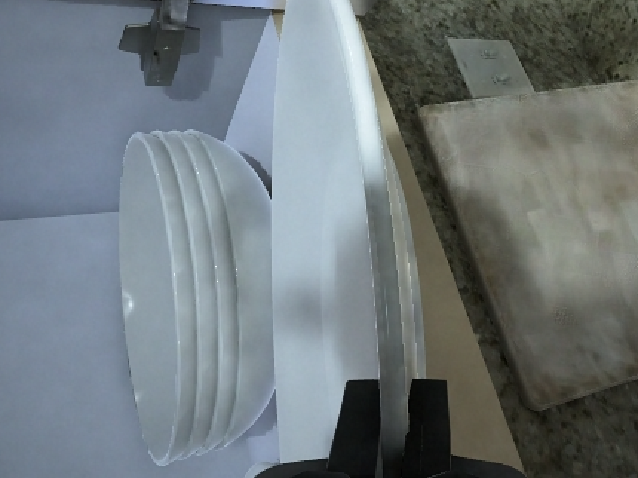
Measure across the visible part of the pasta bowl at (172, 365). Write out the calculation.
Actual size ≈ 19.4 cm
Opposite edges: (145, 133), (170, 461)
Size in the image = √((170 - 145)² + (461 - 133)²) = 329 px
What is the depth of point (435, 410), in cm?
11.7
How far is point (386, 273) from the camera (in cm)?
11.2
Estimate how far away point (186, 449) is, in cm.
41.0
